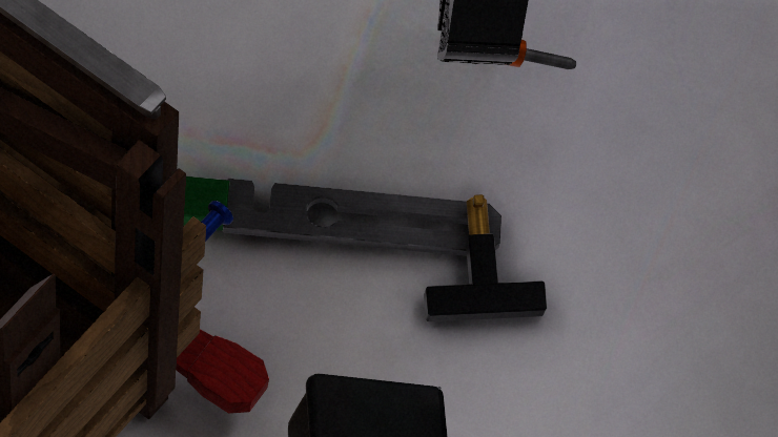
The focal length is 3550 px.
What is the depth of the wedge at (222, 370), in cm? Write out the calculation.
Physical size ≈ 2.3 cm
Edge pixels: (205, 397), (240, 345)
Size in pixels = √((240 - 205)² + (397 - 345)²) = 63 px
Distance from the camera = focal length × physical size / size in pixels = 3550 × 2.3 / 63 = 129.6 cm
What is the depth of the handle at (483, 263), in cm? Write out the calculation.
Physical size ≈ 4.8 cm
Edge pixels: (480, 194), (486, 319)
Size in pixels = √((486 - 480)² + (319 - 194)²) = 125 px
Distance from the camera = focal length × physical size / size in pixels = 3550 × 4.8 / 125 = 136.3 cm
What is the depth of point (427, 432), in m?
1.046
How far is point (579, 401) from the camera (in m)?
1.350
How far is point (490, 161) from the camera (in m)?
1.397
